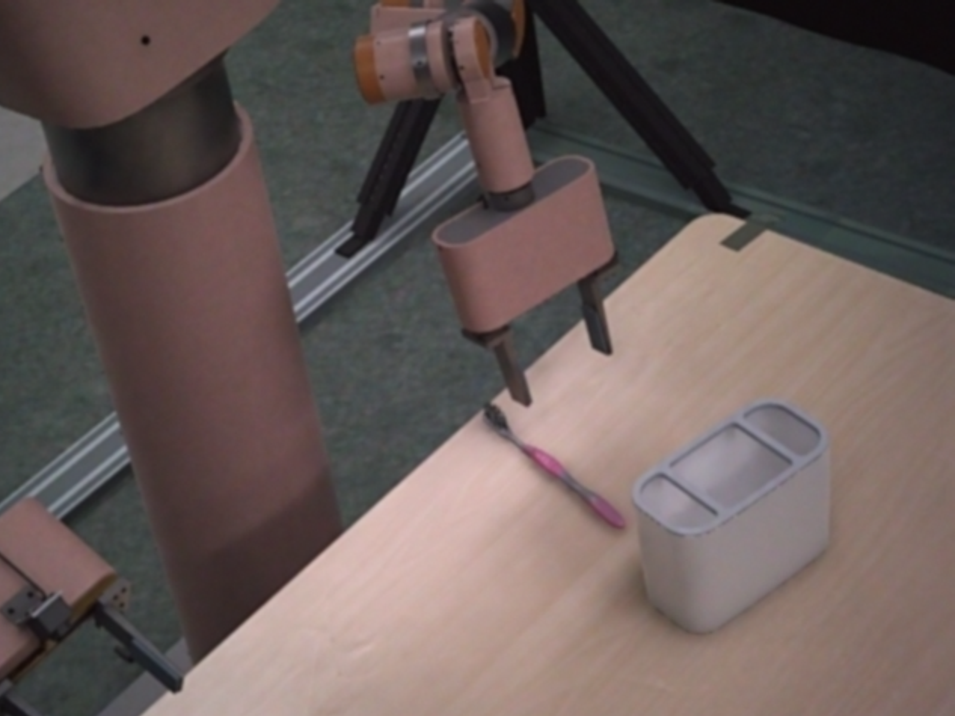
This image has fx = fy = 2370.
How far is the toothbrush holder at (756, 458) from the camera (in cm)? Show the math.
Real size ≈ 16.8 cm
Edges: (644, 577), (829, 447)
Size in the image = sqrt((829 - 644)^2 + (577 - 447)^2) = 226 px
Distance = focal length * real size / size in the image = 2370 * 16.8 / 226 = 176.2 cm
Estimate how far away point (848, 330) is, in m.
2.01
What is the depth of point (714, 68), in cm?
335.7
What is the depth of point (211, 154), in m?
1.91
